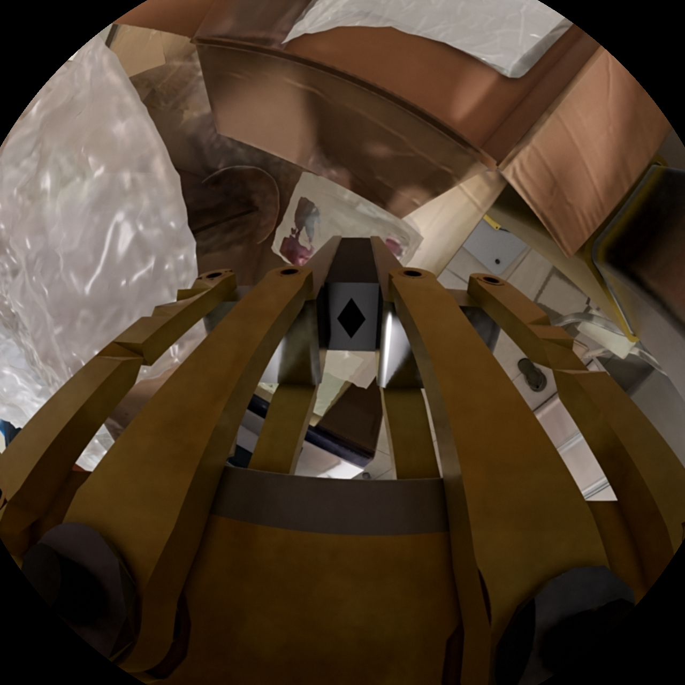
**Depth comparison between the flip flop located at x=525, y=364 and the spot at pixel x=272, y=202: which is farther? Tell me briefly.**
The flip flop located at x=525, y=364 is deeper.

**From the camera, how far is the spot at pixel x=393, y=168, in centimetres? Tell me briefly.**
Depth: 12.8 cm.

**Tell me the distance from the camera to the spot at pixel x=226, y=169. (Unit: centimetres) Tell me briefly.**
Its depth is about 19.1 cm.

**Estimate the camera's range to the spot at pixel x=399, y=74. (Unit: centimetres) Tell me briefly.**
Somewhere near 13.0 cm.

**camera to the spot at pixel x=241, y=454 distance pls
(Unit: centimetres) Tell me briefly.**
Its depth is about 47.3 cm.

